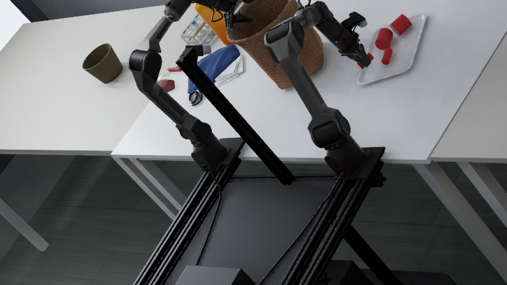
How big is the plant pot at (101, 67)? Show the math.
Real size ≈ 12.2 cm
Opposite edges: (92, 75), (115, 53)
Apparent size = √((115 - 92)² + (75 - 53)²) = 32 px
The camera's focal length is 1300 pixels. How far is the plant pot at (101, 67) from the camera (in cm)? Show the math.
Distance from the camera = focal length × real size / apparent size = 1300 × 12.2 / 32 = 495.6 cm
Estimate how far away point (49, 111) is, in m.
5.107
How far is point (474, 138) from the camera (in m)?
3.351
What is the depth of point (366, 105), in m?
3.762
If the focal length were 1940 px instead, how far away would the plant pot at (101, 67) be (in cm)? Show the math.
Distance from the camera = focal length × real size / apparent size = 1940 × 12.2 / 32 = 739.6 cm
